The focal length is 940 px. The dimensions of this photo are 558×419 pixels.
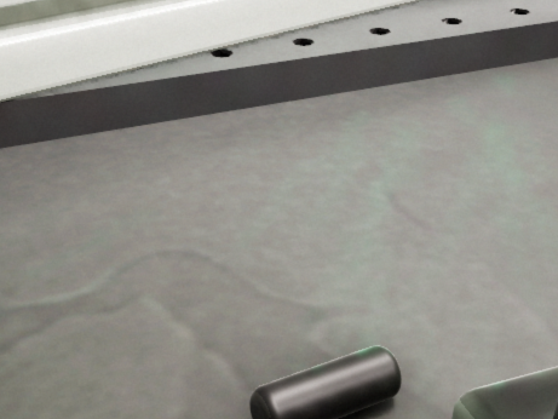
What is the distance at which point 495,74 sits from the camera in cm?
28.7

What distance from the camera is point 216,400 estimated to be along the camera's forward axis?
15.7 centimetres

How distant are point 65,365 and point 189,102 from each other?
109 mm

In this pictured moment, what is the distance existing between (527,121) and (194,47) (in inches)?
3.72

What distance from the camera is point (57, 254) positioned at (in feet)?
0.647

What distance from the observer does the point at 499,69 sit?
0.291 meters

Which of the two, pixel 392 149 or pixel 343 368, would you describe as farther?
pixel 392 149

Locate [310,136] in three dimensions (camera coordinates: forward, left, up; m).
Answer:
(0.248, -0.008, 0.019)

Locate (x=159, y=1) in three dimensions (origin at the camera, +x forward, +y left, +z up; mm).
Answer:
(263, 34, 58)

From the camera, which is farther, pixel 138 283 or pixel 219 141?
pixel 219 141

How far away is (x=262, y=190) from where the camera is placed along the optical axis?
22.2 cm

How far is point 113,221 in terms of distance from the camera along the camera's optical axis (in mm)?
209

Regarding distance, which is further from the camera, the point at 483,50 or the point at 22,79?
the point at 483,50

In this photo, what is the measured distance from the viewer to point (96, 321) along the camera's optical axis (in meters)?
0.176

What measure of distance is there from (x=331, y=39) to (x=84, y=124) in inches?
3.10

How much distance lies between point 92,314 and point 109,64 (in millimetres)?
93

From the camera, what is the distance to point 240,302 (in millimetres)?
182
